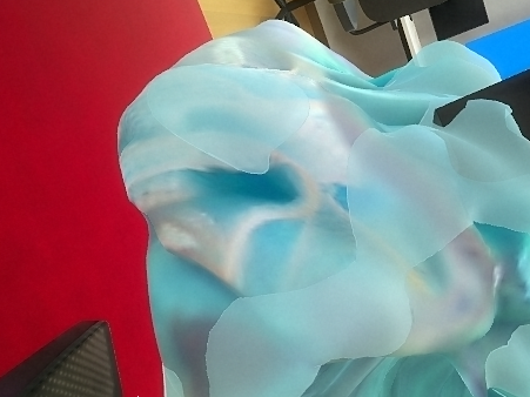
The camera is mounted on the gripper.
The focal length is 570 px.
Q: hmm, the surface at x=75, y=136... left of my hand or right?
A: left
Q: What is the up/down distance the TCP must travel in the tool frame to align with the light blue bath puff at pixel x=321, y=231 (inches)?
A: 0.9 in up
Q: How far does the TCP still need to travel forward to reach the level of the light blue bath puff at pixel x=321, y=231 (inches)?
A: 0.3 in
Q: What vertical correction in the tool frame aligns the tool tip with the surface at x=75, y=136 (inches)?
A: 1.1 in down
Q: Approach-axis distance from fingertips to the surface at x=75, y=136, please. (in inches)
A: 10.5 in
